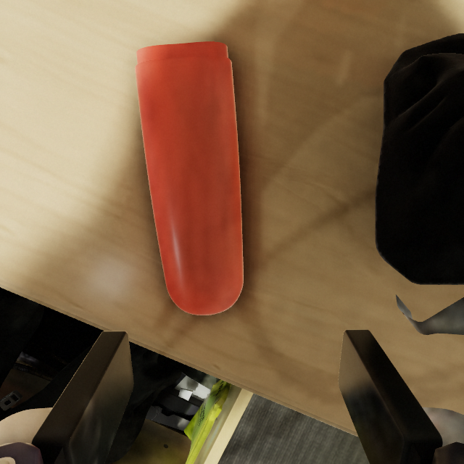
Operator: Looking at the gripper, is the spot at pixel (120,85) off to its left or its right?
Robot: Left
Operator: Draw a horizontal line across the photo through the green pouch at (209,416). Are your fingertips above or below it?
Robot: Above
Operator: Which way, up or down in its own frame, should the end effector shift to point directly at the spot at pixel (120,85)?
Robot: Up
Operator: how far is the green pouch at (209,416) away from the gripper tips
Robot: 24.5 centimeters
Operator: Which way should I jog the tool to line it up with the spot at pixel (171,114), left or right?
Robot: Left
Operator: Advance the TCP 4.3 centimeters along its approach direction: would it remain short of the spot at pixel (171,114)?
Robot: Yes
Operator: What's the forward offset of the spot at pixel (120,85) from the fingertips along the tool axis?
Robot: 7.9 centimeters
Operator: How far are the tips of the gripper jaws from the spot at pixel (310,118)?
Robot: 11.2 centimeters
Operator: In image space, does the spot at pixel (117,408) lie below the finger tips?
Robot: Yes
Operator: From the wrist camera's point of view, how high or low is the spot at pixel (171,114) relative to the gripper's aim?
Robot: Up by 7.3 centimeters
